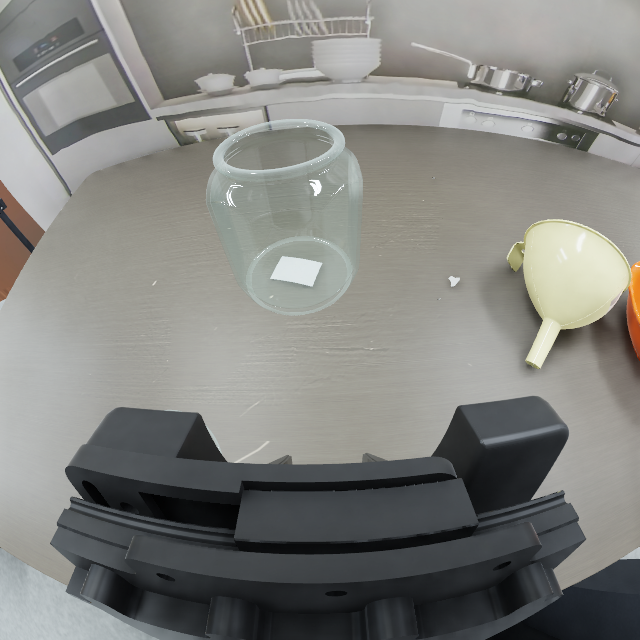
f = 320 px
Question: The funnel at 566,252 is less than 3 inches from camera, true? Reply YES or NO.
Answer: NO.

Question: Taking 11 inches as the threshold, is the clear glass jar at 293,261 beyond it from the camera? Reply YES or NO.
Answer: NO.

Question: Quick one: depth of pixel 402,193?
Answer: ~15.2 inches.

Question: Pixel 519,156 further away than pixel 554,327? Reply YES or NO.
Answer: YES.

